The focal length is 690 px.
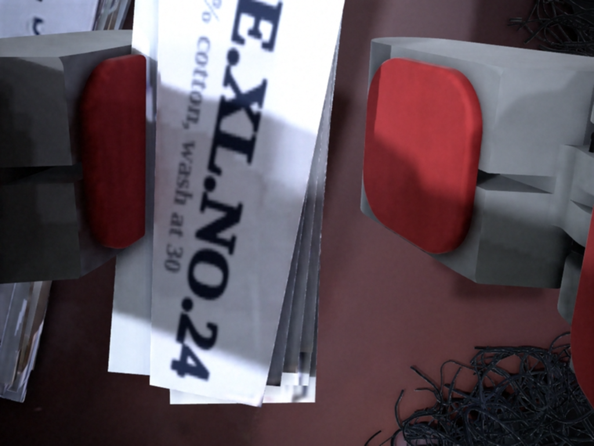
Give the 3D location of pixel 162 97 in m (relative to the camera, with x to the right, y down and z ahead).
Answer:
(-0.022, -0.020, 0.112)

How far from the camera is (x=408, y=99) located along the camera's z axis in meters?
0.116

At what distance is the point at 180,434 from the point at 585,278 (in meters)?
0.249

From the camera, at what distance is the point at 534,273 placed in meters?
0.109

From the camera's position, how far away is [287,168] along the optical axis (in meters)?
0.115

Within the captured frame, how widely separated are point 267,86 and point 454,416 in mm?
230

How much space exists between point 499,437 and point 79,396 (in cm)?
17.7

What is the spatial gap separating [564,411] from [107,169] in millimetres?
243

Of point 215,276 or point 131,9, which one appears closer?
point 215,276

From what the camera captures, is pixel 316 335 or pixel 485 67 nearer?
pixel 485 67

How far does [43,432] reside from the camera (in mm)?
294

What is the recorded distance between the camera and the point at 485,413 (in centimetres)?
28.9

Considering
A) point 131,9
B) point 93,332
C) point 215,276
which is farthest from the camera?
point 93,332

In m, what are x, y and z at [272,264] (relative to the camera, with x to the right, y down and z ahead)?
(-0.004, 0.007, 0.119)

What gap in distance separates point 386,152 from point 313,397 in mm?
60

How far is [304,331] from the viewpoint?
13.5 centimetres

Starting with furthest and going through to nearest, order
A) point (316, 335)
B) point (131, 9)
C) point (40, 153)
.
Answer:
point (131, 9), point (316, 335), point (40, 153)

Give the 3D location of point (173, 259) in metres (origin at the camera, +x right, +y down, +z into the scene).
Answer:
(-0.022, 0.006, 0.120)

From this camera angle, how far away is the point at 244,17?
0.109 m

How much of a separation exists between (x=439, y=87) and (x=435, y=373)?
210mm

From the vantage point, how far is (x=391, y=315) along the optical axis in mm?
288

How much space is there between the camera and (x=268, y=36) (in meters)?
0.110
